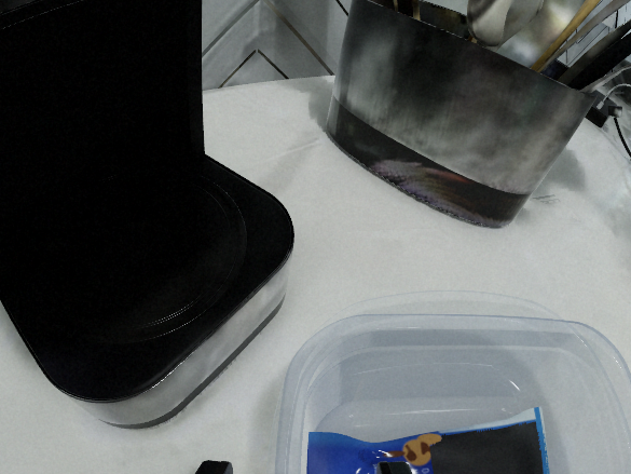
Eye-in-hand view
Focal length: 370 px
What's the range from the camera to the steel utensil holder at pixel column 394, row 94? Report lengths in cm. 24.9 centimetres
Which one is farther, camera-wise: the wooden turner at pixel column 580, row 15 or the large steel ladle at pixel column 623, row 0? The wooden turner
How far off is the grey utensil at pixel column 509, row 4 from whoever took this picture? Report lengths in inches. 7.5 inches
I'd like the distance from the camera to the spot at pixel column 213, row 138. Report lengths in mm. 309 millimetres
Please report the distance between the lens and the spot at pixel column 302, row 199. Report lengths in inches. 10.6 inches
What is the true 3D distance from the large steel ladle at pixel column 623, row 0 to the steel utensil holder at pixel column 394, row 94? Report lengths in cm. 19.0 centimetres
